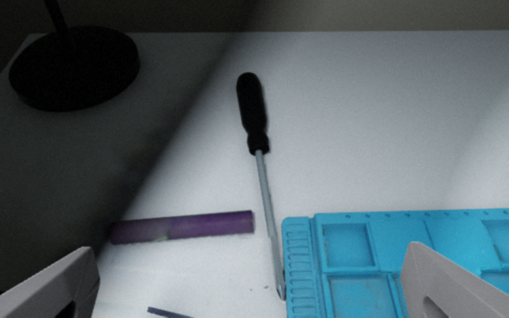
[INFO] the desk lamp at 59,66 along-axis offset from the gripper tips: 32 cm
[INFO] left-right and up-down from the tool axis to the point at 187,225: Left 5 cm and down 10 cm
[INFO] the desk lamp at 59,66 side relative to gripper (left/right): Left
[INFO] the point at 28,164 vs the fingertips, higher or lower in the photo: Higher
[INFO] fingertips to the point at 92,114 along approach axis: 28 cm
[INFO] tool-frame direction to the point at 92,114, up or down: Down
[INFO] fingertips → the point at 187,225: 18 cm
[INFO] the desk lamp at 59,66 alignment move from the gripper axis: Left 20 cm and down 3 cm
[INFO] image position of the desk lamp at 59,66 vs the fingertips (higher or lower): Higher
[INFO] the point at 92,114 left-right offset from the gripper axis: Left 16 cm
